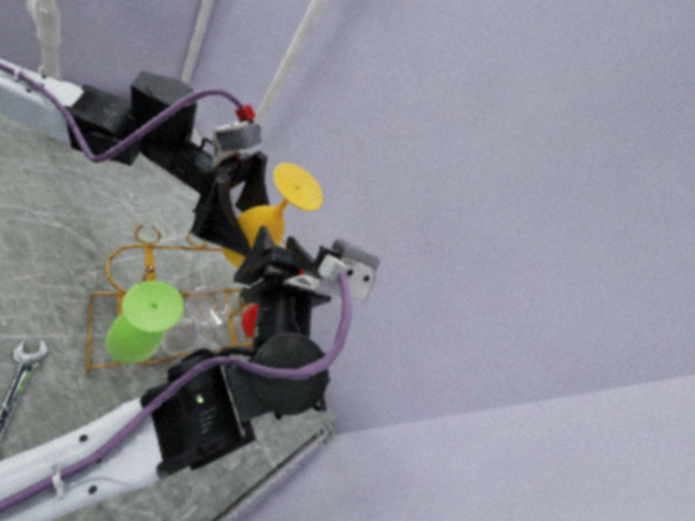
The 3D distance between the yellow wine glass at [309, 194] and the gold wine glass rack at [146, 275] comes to 26.3 cm.
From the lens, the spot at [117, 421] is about 22.9 cm away.
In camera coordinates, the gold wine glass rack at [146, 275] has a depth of 45.0 cm.
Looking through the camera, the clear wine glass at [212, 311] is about 48.2 cm away.
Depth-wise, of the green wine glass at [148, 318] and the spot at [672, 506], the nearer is the spot at [672, 506].
